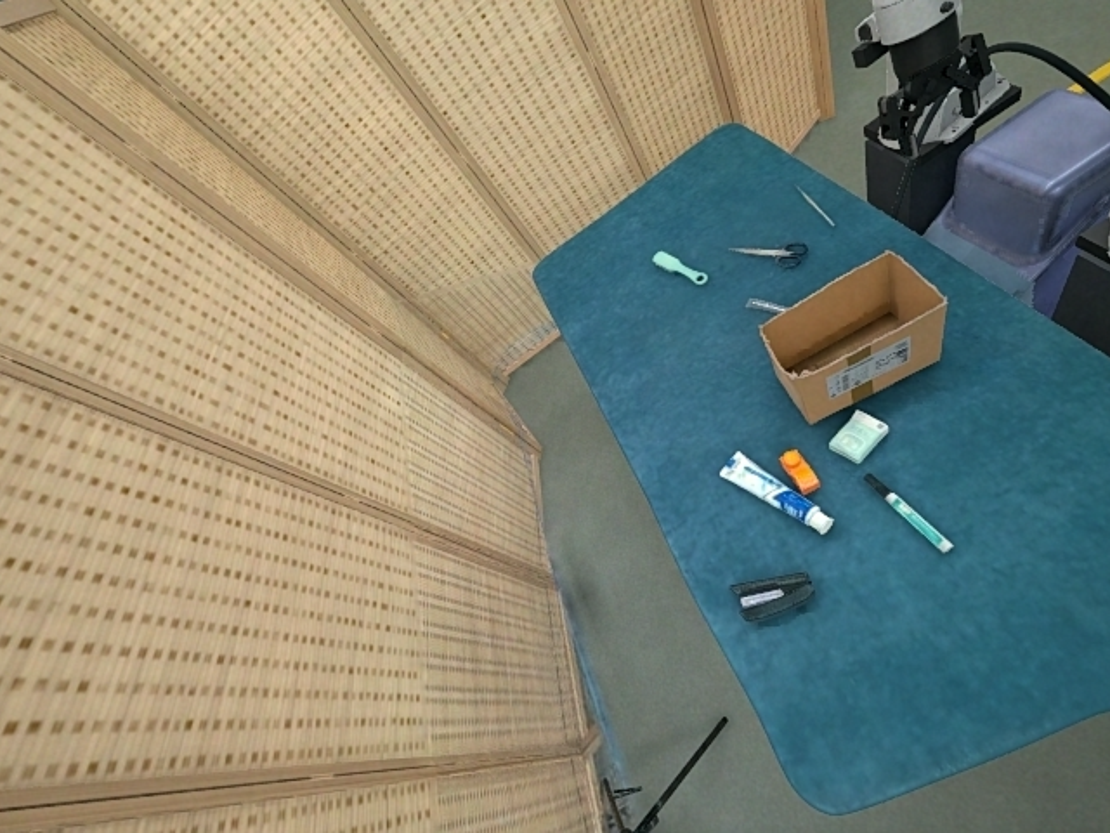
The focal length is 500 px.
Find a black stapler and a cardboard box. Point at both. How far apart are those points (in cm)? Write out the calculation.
Black stapler: at (772, 604), depth ≈ 75.9 cm
Cardboard box: at (850, 361), depth ≈ 76.2 cm
Difference across the image ≈ 39.0 cm
Depth difference = 76.2 − 75.9 = 0.3 cm
Distance = √(difference across the image² + depth difference²) = √(39.0² + 0.3²) = 39.0 cm
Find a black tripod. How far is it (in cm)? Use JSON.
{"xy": [642, 825], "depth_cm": 112.4}
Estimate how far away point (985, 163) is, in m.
0.93
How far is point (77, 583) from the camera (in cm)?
66.1
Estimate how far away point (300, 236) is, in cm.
143.3
